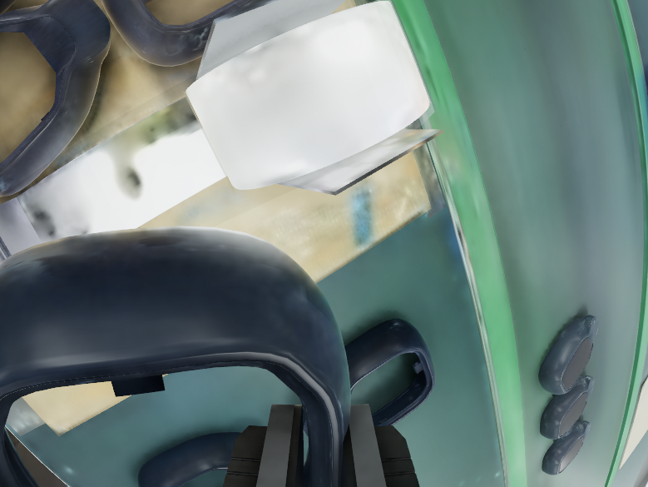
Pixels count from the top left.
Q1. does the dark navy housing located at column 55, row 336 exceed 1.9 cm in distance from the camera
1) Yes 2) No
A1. 1

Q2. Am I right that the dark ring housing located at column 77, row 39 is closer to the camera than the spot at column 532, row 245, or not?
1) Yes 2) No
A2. 1

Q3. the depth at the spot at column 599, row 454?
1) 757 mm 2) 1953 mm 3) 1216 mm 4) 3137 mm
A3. 1

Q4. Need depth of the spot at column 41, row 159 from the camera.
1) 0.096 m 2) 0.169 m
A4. 2

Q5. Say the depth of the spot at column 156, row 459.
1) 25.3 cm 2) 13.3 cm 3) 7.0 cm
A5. 1

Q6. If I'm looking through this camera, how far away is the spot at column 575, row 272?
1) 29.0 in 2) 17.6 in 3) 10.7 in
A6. 2

